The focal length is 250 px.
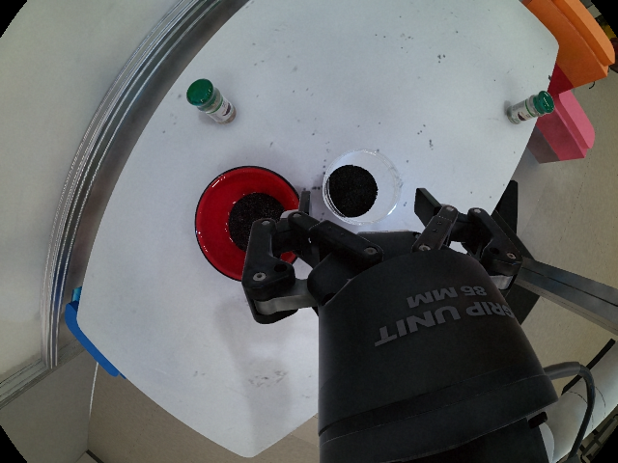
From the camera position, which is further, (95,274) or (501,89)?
(95,274)

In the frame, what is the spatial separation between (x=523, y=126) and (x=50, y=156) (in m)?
1.016

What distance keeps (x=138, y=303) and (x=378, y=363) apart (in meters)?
0.525

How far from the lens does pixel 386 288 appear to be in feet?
0.220

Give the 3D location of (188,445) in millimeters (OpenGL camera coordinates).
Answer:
(-830, -1476, -1144)

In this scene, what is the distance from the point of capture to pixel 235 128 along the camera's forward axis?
0.365 meters

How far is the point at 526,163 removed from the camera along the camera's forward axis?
0.829 meters

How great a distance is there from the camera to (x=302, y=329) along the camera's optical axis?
39.8cm

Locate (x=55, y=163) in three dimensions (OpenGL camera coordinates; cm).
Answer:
(-60.8, 16.3, -36.6)

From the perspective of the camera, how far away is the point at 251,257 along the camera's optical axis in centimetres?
11.8

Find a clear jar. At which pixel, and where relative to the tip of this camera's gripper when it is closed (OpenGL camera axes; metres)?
(390, 194), offset (0.032, 0.004, -0.022)

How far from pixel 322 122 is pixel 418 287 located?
346 mm

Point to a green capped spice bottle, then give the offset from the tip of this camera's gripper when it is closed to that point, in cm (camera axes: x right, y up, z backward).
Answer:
(221, 114), offset (-17.2, 14.0, -12.1)

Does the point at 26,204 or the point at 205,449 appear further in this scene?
the point at 205,449

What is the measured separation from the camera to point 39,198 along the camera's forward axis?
0.358 metres

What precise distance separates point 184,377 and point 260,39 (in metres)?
0.680

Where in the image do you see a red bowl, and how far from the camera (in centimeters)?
(228, 186), 34.2 centimeters

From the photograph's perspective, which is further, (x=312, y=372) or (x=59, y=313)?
(x=59, y=313)

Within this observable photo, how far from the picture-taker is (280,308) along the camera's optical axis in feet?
0.363

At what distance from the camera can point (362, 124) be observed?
0.354 m
